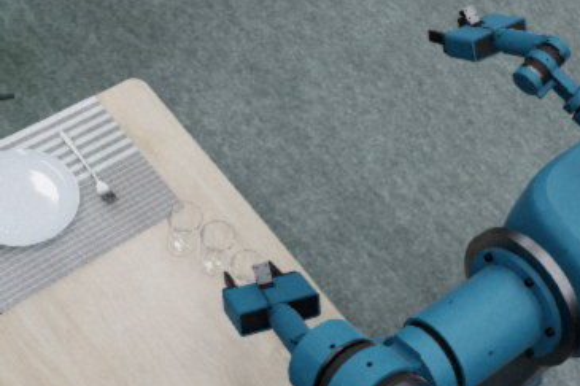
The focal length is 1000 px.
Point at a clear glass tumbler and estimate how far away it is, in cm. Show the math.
Location: (213, 242)
Endpoints: (198, 244), (231, 251)
Span in the image = sqrt((231 - 198)^2 + (251 - 244)^2) = 34 px
Actual span: about 6.0 cm
Distance from the camera = focal length * actual span / span in the image = 1000 * 6.0 / 34 = 176.5 cm
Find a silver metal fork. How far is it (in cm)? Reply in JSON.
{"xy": [100, 186], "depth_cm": 187.3}
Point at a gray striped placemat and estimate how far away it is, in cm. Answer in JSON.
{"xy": [83, 242], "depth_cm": 181.2}
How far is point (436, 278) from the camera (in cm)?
266.3
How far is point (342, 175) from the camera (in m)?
2.748
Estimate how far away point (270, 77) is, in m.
2.850
